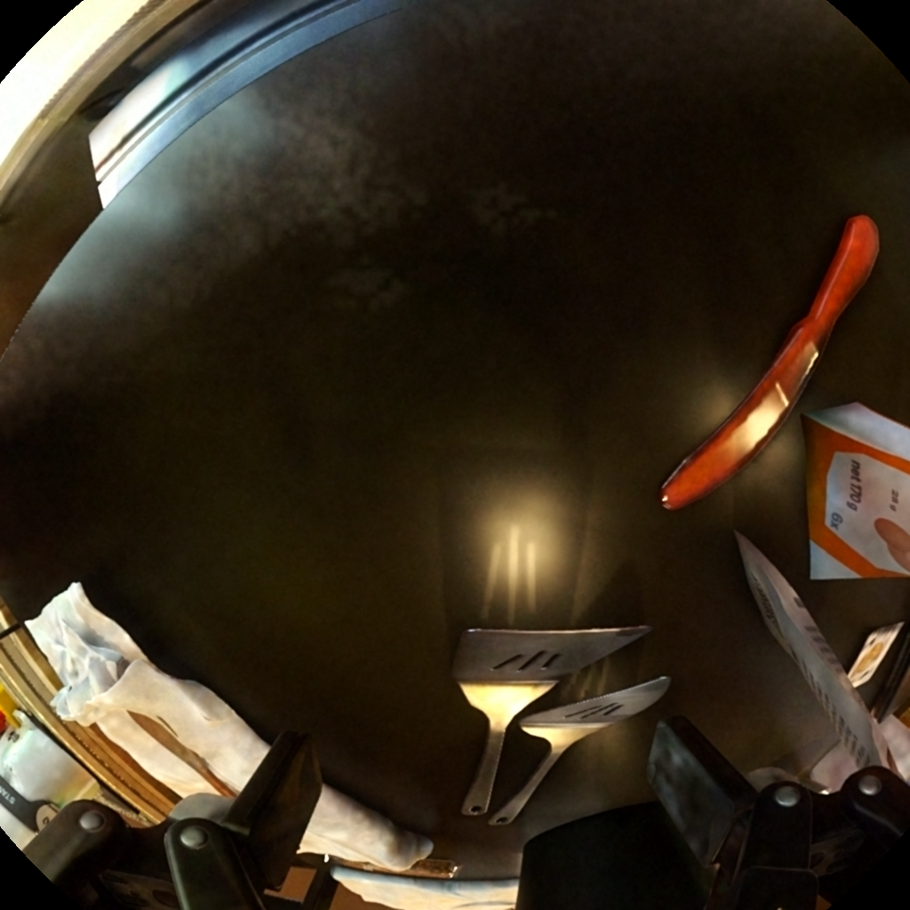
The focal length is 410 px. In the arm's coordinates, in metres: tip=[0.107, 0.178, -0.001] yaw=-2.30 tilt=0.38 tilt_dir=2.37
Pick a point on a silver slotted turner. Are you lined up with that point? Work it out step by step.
Silver slotted turner: at (488, 688)
Going straight down, the gripper lands at: (483, 654)
Offset right in the picture ≈ 0.006 m
Offset up in the picture ≈ -0.062 m
Picture right, in the arm's axes = (cos(yaw), sin(yaw)) = (cos(-2.30), sin(-2.30)) = (-0.666, -0.746)
Picture up, in the arm's axes = (-sin(yaw), cos(yaw)) = (0.746, -0.666)
Move = offset right × picture right + offset up × picture up = 0.006 × (-0.666, -0.746) + (-0.062) × (0.746, -0.666) = (-0.050, 0.037) m
Goal = tip + move = (0.107, 0.178) + (-0.050, 0.037) = (0.057, 0.215) m
Distance to move = √((-0.050)² + 0.037²) = 0.062 m
Lined up (within 0.02 m)? 0.062 ≥ 0.02, so no
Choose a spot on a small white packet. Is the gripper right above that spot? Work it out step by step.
Small white packet: at (862, 660)
Going straight down, the gripper lands at: (483, 654)
Offset right in the picture ≈ 0.340 m
Offset up in the picture ≈ -0.125 m
Picture right, in the arm's axes = (cos(yaw), sin(yaw)) = (cos(-2.30), sin(-2.30)) = (-0.666, -0.746)
Picture up, in the arm's axes = (-sin(yaw), cos(yaw)) = (0.746, -0.666)
Move = offset right × picture right + offset up × picture up = 0.340 × (-0.666, -0.746) + (-0.125) × (0.746, -0.666) = (-0.320, -0.170) m
Goal = tip + move = (0.107, 0.178) + (-0.320, -0.170) = (-0.213, 0.008) m
Distance to move = √((-0.320)² + (-0.170)²) = 0.362 m
Lined up (within 0.02 m)? 0.362 ≥ 0.02, so no
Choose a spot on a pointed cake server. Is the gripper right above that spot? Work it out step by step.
Pointed cake server: at (543, 725)
Going straight down, the gripper lands at: (483, 654)
Offset right in the picture ≈ 0.039 m
Offset up in the picture ≈ -0.101 m
Picture right, in the arm's axes = (cos(yaw), sin(yaw)) = (cos(-2.30), sin(-2.30)) = (-0.666, -0.746)
Picture up, in the arm's axes = (-sin(yaw), cos(yaw)) = (0.746, -0.666)
Move = offset right × picture right + offset up × picture up = 0.039 × (-0.666, -0.746) + (-0.101) × (0.746, -0.666) = (-0.101, 0.038) m
Goal = tip + move = (0.107, 0.178) + (-0.101, 0.038) = (0.006, 0.216) m
Distance to move = √((-0.101)² + 0.038²) = 0.108 m
Lined up (within 0.02 m)? 0.108 ≥ 0.02, so no
